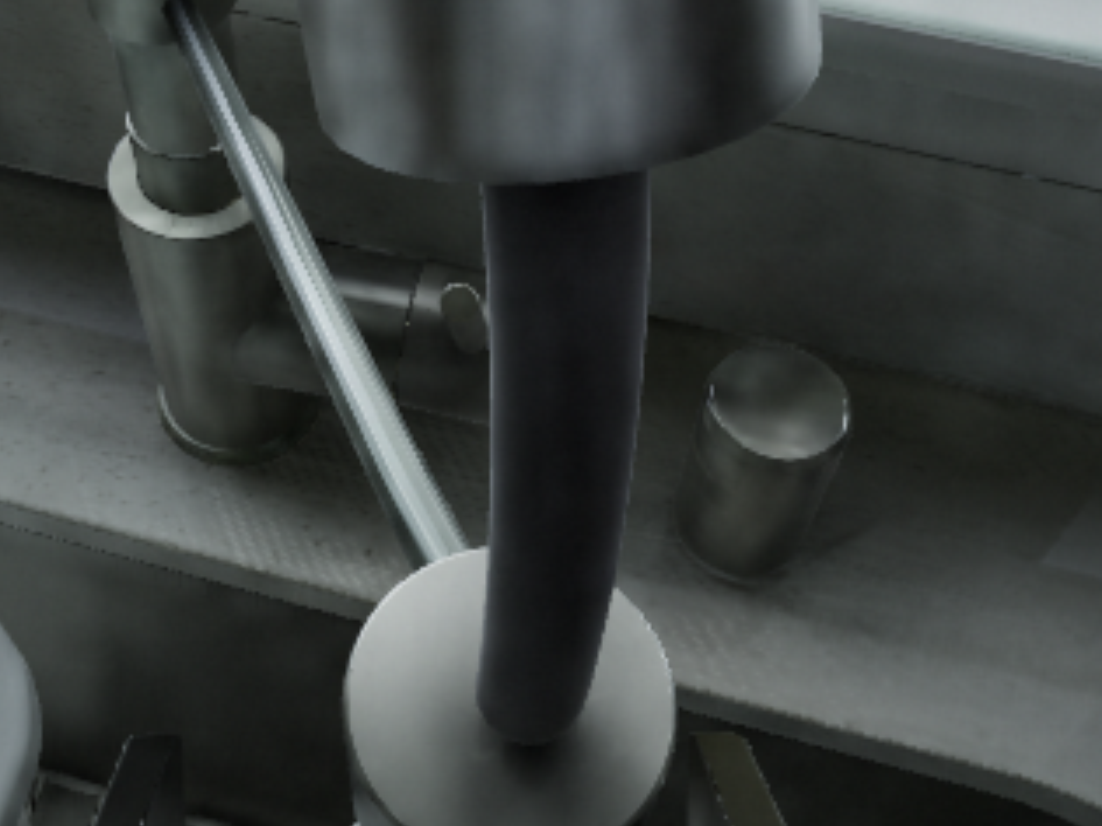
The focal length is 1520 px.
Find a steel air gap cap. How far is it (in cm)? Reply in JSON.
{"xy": [743, 460], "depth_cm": 41.3}
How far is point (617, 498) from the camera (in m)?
0.11
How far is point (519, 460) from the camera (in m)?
0.10
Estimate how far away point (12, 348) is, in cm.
51.1
